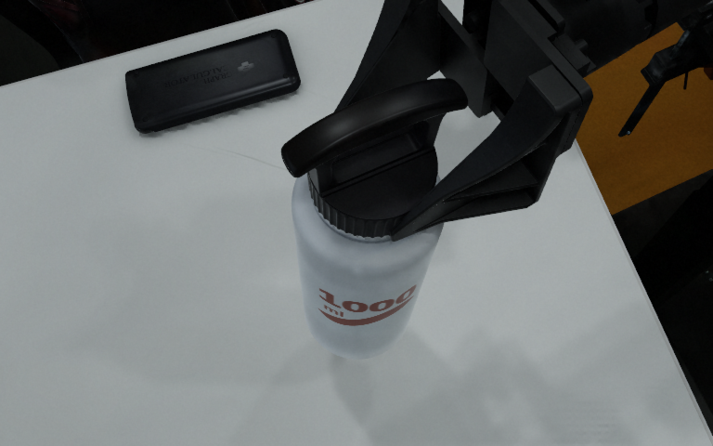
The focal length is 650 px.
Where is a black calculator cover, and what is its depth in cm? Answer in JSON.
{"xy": [234, 80], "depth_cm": 73.6}
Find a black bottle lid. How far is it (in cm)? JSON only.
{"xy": [369, 149], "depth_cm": 33.9}
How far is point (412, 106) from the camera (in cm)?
29.9
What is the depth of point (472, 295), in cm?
64.6
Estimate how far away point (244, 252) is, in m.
0.68
